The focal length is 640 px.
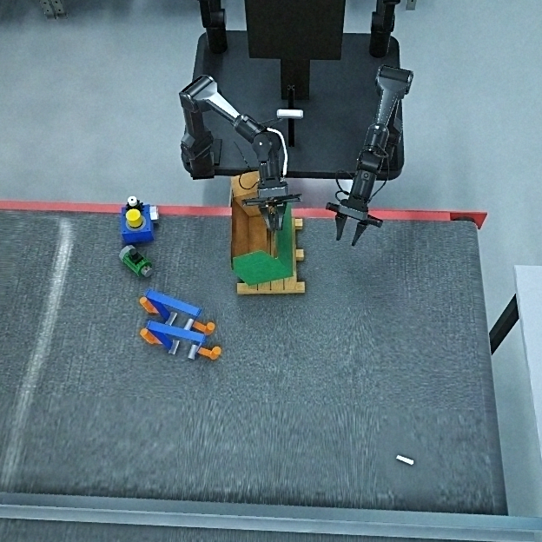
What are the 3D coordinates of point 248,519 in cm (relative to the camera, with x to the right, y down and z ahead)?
(-5.5, 61.6, 157.5)

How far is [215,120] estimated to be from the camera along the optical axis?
229.0 centimetres

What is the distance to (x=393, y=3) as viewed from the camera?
6.750 feet

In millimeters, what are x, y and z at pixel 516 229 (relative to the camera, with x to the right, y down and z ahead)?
(1118, -188, 2921)

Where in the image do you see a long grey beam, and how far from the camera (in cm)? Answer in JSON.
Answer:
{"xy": [496, 524], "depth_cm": 151.2}

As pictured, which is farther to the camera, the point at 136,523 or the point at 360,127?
the point at 360,127

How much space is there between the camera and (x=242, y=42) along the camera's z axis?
2.470m

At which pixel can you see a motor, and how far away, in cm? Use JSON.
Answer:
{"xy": [134, 261], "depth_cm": 191.8}

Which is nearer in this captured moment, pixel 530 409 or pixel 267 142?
pixel 267 142

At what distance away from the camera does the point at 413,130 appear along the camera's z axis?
3.220 m

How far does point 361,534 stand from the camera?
5.157 ft

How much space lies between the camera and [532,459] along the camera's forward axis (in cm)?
242.2

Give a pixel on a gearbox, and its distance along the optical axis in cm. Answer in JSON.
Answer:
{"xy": [150, 212], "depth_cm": 201.4}

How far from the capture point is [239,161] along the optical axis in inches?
86.62

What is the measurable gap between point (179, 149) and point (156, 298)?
158.6cm

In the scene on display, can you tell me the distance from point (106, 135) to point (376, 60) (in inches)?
58.69

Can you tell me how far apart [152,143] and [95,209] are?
1.217 meters

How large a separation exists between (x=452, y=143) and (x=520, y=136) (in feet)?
1.129

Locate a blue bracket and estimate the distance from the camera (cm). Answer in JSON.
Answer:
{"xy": [149, 303], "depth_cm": 186.2}

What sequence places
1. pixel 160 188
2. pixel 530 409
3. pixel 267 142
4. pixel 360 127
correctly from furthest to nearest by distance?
pixel 160 188
pixel 530 409
pixel 360 127
pixel 267 142

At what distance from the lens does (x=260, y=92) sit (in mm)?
2347
